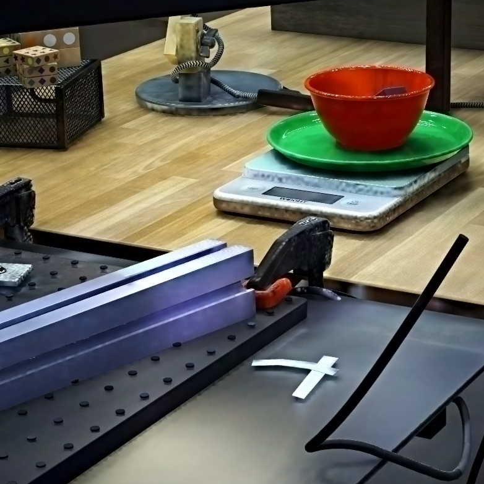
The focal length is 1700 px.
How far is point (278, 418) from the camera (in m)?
1.008
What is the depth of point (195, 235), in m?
1.323
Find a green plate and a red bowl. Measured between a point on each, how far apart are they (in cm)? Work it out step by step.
Green plate: pixel (290, 139), depth ~ 146.5 cm
Red bowl: pixel (354, 92), depth ~ 147.8 cm
Offset in the image plane ~ 6.9 cm
Depth offset = 147.8 - 146.5 = 1.3 cm
Total distance = sqrt(offset in the image plane**2 + depth offset**2) = sqrt(6.9**2 + 1.3**2) = 7.0 cm
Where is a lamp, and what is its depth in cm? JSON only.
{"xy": [200, 93], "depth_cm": 165.7}
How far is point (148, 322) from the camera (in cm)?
107.4
